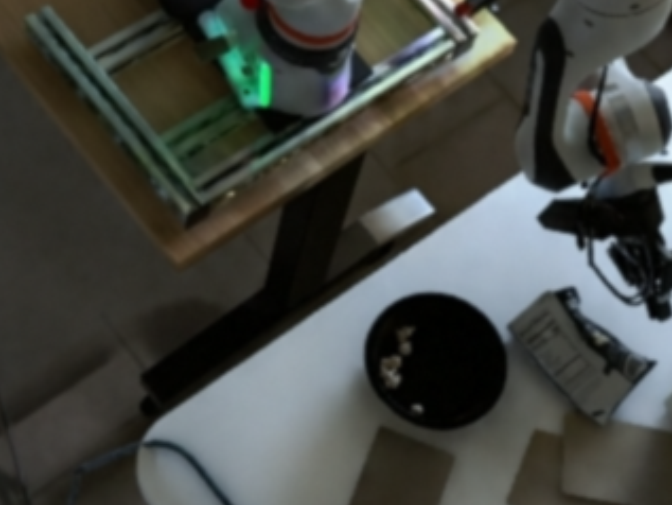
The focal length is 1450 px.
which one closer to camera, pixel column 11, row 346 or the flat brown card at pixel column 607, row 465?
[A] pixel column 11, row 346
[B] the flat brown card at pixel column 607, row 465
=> [B]
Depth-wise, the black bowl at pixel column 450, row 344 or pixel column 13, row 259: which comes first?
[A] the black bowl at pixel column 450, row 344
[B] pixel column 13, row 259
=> [A]
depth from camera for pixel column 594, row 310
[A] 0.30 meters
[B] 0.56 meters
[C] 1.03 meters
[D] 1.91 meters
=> [D]
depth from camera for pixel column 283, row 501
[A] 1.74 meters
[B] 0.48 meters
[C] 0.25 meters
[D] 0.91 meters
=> [A]
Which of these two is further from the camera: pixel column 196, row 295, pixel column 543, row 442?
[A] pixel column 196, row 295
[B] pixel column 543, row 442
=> [A]
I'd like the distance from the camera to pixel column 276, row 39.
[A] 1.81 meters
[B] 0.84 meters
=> [A]
